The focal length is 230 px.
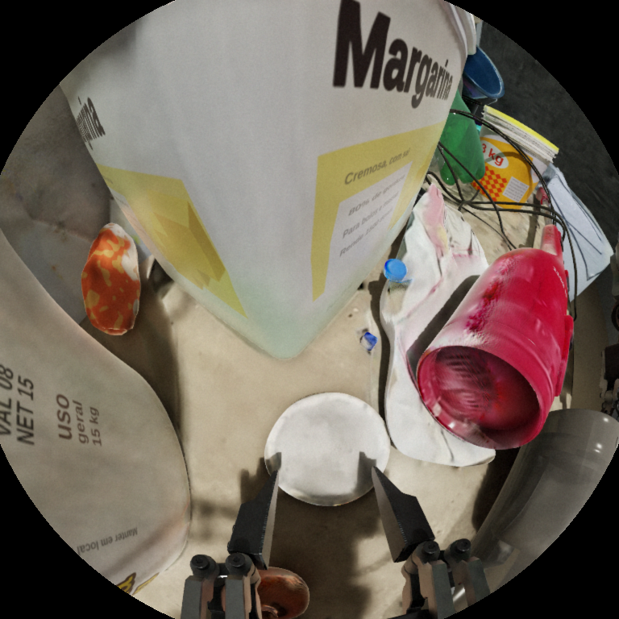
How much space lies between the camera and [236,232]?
65 millimetres

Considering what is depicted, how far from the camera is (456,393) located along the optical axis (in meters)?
0.14

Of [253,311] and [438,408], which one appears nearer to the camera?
[253,311]

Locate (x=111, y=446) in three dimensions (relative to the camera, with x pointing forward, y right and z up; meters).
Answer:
(0.069, -0.096, -0.067)

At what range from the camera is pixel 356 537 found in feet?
0.36

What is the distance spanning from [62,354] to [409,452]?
0.21m

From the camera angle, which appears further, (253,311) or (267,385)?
(267,385)

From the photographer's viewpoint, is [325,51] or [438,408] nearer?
[325,51]

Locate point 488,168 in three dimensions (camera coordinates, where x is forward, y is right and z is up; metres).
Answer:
(0.309, 0.360, 0.284)

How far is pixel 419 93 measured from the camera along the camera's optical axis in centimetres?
6.1

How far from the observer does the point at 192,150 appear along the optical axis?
0.128ft

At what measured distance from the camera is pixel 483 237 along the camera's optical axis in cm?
28.3

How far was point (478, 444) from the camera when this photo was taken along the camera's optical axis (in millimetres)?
122

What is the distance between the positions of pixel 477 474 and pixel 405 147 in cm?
24.5

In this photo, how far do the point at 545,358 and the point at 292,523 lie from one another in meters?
0.19

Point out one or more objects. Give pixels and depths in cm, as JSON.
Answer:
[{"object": "black power cord", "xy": [453, 111], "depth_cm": 22.9}]

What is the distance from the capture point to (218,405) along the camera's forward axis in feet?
0.54

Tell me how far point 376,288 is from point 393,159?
14.9cm
